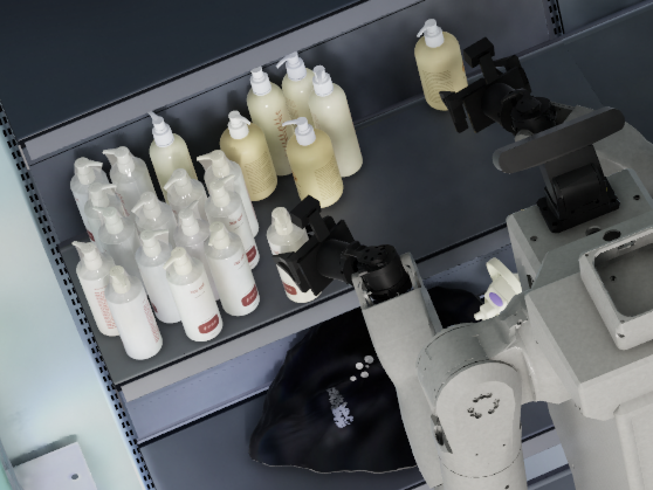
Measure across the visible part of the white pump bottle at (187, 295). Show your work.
Actual span ≈ 5.8 cm
Endpoints: (174, 300), (210, 287)
Span in pixels = √((210 − 174)² + (300 − 287)²) = 38 px
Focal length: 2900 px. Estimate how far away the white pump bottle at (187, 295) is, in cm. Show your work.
Depth = focal length × actual span / span in pixels = 2900 × 5.8 / 38 = 442.6 cm
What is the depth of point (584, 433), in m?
3.890
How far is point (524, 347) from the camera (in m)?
3.769
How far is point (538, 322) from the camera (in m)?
3.603
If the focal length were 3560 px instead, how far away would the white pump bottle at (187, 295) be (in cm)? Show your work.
Depth = focal length × actual span / span in pixels = 3560 × 5.8 / 38 = 543.4 cm
